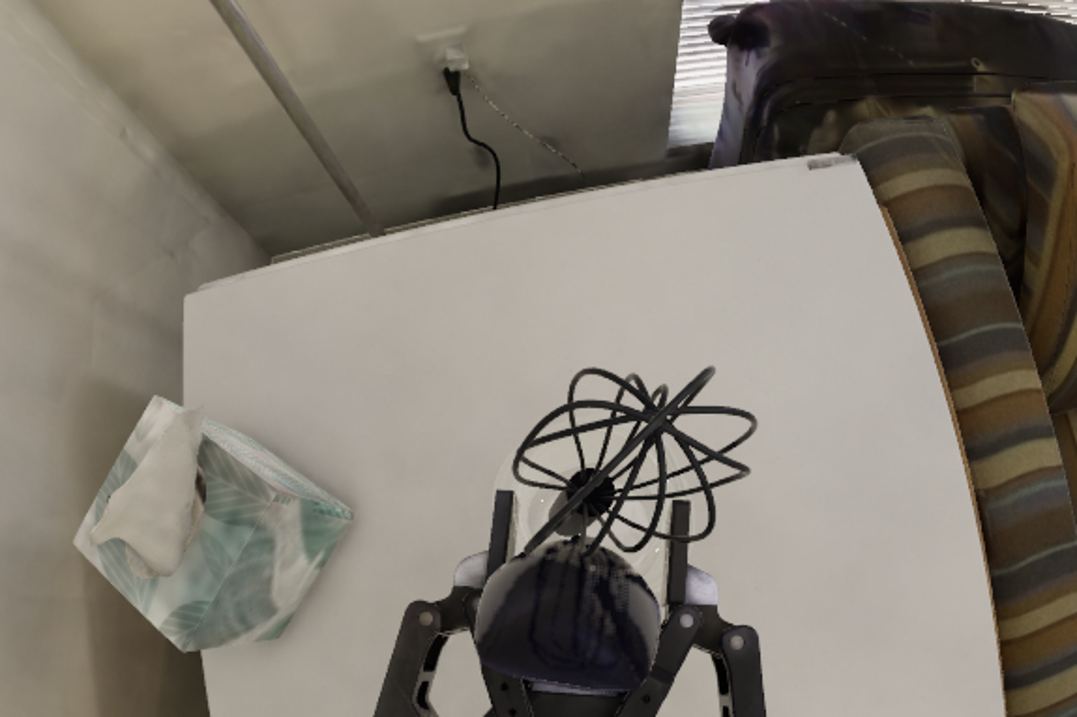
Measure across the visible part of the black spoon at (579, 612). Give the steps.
Real span ≈ 5.2 cm
Opposite edges: (481, 596), (661, 626)
Span in pixels = sqrt((661 - 481)^2 + (626 - 596)^2) = 182 px
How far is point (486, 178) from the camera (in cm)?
113.5
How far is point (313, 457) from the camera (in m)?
0.49
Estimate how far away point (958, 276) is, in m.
0.51
